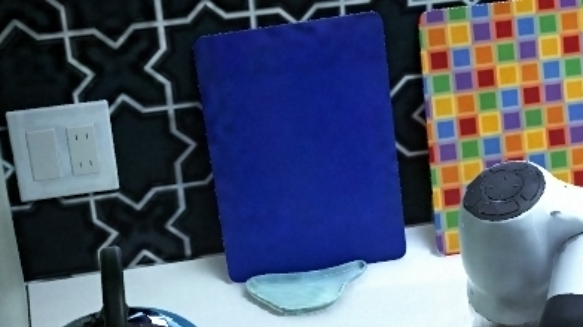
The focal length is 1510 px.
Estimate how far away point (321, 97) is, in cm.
184.1
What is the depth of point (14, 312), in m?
1.593
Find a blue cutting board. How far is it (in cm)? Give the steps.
Pixel: (296, 140)
Opposite edges: (211, 161), (393, 134)
Span in pixels = sqrt((393 - 211)^2 + (161 - 134)^2) = 184 px
Real span ≈ 22.7 cm
Depth = focal length * real span / span in pixels = 1510 * 22.7 / 184 = 186.3 cm
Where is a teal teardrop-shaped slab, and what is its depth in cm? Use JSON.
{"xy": [296, 287], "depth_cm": 186.0}
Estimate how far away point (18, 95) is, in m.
1.763
